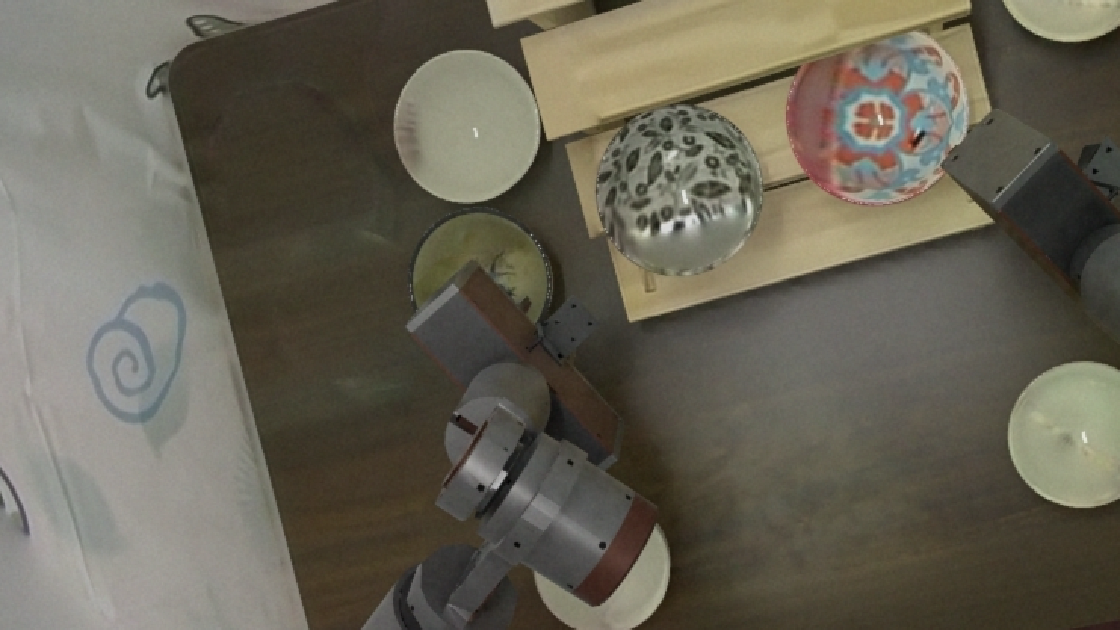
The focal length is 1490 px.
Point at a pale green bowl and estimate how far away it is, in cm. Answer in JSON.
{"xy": [1067, 420], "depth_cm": 113.4}
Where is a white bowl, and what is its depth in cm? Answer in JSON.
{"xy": [482, 112], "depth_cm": 117.6}
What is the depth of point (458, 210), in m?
1.142
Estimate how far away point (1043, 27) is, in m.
1.088
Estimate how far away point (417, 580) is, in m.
0.851
